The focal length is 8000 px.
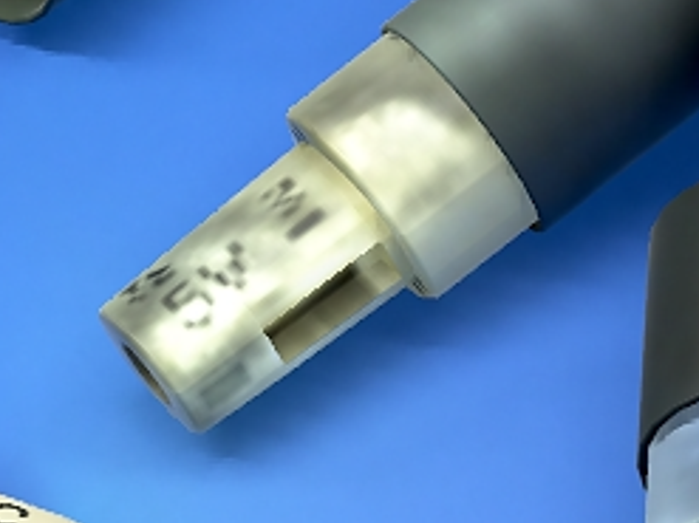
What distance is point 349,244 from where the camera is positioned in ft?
2.17

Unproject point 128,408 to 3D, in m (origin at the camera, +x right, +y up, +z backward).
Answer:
(-0.019, -0.012, -0.675)

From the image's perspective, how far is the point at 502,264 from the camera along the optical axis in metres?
0.67

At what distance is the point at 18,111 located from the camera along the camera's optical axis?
70.6 centimetres

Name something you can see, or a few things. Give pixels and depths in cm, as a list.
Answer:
- assembly (471, 145): 66.1 cm

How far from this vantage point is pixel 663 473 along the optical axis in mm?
629

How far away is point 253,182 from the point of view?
26.35 inches

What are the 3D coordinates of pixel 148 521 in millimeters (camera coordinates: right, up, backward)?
(-17, -22, -665)

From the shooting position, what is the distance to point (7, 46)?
2.340 ft

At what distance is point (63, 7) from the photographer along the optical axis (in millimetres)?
715

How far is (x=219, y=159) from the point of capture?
694 millimetres
